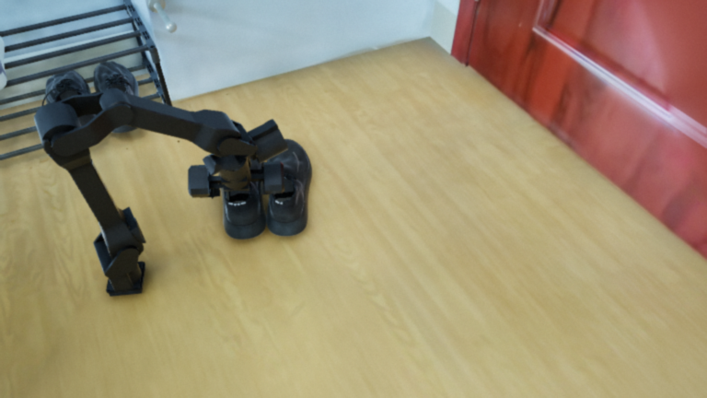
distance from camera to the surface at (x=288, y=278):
112.1 cm
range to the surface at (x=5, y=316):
104.7 cm
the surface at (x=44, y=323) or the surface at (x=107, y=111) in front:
the surface at (x=107, y=111)
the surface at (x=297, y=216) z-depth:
118.0 cm
